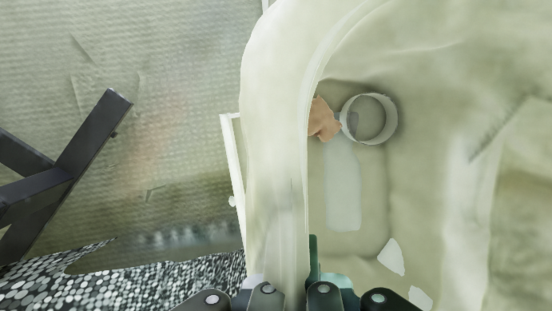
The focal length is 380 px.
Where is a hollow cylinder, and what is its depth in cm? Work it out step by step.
Pixel: (393, 120)
Edge pixels: (339, 119), (398, 119)
Span in pixels = 398 − 339 = 59 px
Real span ≈ 6.1 cm
Depth = focal length × real span ÷ span in pixels = 380 × 6.1 ÷ 59 = 39.3 cm
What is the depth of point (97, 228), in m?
1.230
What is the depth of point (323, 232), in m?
0.433
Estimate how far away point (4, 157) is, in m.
1.049
